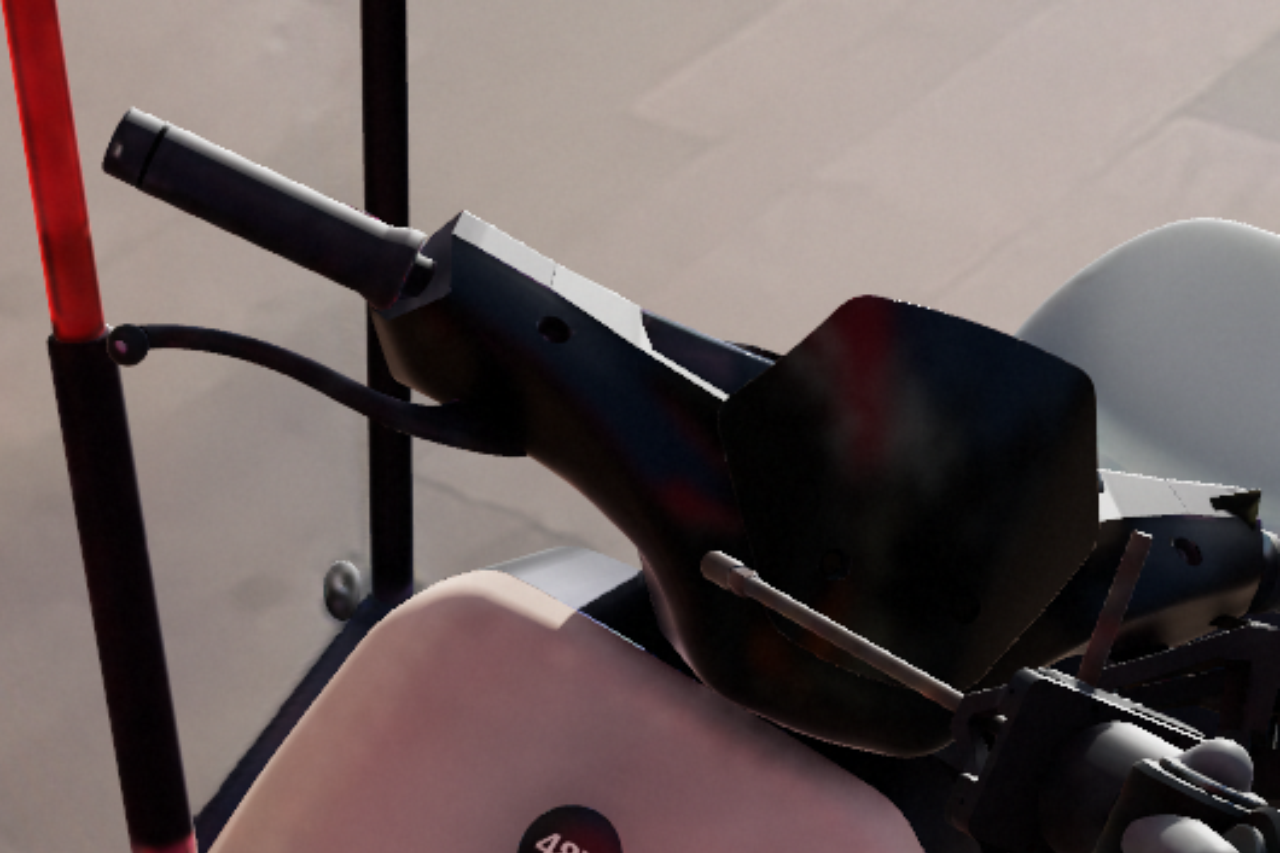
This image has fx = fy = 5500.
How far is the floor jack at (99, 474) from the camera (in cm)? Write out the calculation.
Physical size ≈ 4.2 cm
Endpoints: (70, 479), (137, 469)
Apparent size = √((137 − 70)² + (479 − 469)²) = 68 px
Distance = focal length × physical size / apparent size = 5500 × 4.2 / 68 = 339.7 cm
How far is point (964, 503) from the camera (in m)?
2.42
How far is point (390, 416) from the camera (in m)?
2.45
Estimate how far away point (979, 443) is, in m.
2.42
